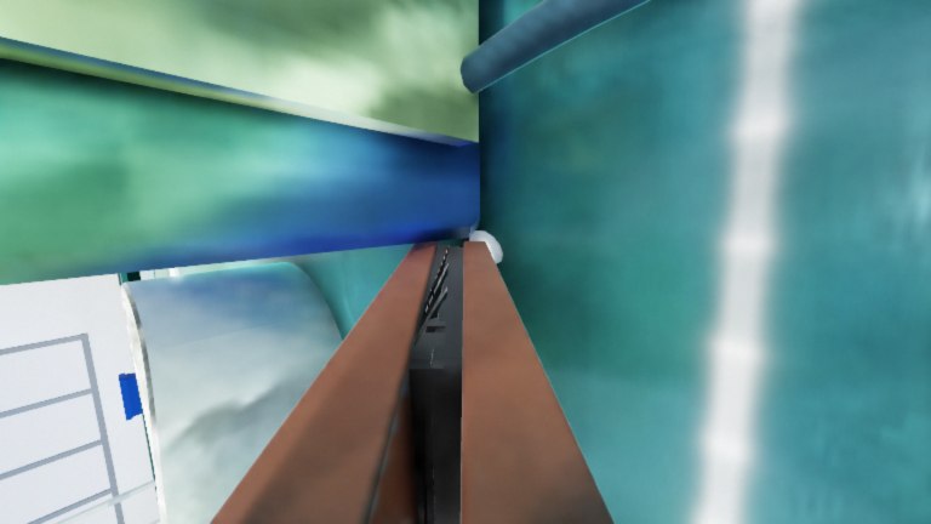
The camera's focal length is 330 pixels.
How far forward of the tool tip is the spot at (260,431), along the tool axis (centimetres)?
1.2 cm

my fingertips and the spot at (395,255): how far apart?
A. 5.3 cm
B. 9.0 cm
C. 3.1 cm
C

Horizontally speaking, is the spot at (260,431) right of the tool tip?
A. Yes
B. No
B

Checking: how far is the spot at (181,376) from my camera right now?
A. 4.2 cm
B. 8.8 cm
B

The spot at (181,376): lateral and vertical shift needed to align the TCP?
A. left: 7.2 cm, up: 2.7 cm
B. right: 7.2 cm, up: 2.7 cm
C. right: 7.2 cm, down: 2.7 cm
D. left: 7.2 cm, down: 2.7 cm
D

